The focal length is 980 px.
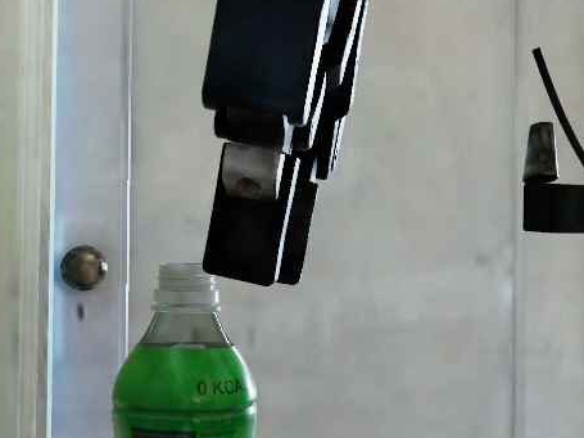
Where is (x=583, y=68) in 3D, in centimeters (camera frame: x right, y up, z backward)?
(39.8, 20.5, -135.9)

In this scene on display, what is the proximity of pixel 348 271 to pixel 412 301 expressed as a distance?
97mm

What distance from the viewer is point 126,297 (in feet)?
4.000

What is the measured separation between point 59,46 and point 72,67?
2.9 cm

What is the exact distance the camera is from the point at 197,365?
418 mm

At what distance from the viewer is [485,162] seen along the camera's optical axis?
1337mm

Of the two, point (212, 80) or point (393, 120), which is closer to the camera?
point (212, 80)

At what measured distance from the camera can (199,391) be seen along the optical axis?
41.3 cm

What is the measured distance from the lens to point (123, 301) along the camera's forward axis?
3.992ft

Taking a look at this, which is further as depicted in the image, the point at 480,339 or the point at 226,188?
the point at 480,339

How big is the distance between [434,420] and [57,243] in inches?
21.63

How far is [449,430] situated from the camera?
4.327ft

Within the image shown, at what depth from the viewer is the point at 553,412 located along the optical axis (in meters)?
1.340

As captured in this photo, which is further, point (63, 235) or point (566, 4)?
point (566, 4)

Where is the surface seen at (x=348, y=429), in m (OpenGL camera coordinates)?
(0.074, -0.277, -1.287)

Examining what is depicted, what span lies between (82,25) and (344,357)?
21.31 inches

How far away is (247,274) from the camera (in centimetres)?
27.6
